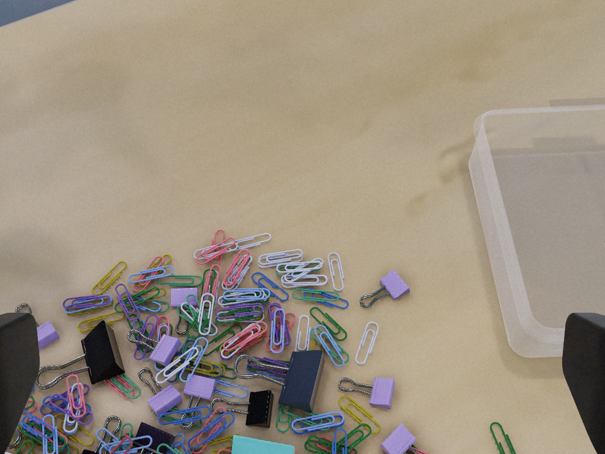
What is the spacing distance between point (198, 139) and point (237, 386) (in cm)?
19.7

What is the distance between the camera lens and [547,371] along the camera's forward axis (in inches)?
16.27

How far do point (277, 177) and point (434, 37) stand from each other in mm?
190

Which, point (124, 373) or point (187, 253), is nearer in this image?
point (124, 373)

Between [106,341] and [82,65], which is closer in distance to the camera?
[106,341]

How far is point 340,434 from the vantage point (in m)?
0.395

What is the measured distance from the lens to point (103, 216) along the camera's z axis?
489mm

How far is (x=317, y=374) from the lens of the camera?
1.311 ft

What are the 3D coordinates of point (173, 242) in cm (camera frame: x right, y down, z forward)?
(-8.4, 1.0, 47.4)

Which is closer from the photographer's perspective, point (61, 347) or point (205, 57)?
point (61, 347)

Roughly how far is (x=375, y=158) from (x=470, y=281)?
0.379 feet

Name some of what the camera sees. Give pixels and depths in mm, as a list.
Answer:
- purple binder clip [170, 399]: 401 mm
- large black binder clip [97, 361]: 414 mm
- dark blue binder clip [311, 362]: 404 mm

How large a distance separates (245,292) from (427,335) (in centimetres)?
11.1

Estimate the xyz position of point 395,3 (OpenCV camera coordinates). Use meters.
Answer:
(0.079, -0.188, 0.616)

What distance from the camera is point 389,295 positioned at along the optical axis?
0.446m

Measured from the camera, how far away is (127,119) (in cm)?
54.3

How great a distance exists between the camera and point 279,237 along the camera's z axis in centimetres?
47.5

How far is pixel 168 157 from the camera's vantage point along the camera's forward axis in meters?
0.519
